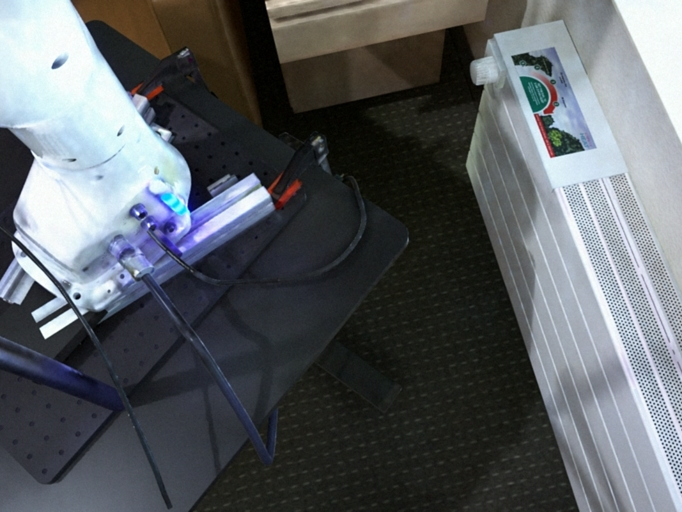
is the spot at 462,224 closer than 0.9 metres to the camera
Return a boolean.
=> false
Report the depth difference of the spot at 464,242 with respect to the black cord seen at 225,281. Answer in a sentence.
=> It's 0.86 metres farther away.
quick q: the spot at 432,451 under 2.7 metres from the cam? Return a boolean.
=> true
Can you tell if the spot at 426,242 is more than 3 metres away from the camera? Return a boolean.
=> false
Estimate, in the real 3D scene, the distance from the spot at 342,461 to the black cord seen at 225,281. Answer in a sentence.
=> It's about 0.82 metres.
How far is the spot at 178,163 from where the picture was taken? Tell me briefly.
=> Maybe 0.78 metres.
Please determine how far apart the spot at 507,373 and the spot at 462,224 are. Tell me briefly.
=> Close to 0.38 metres.
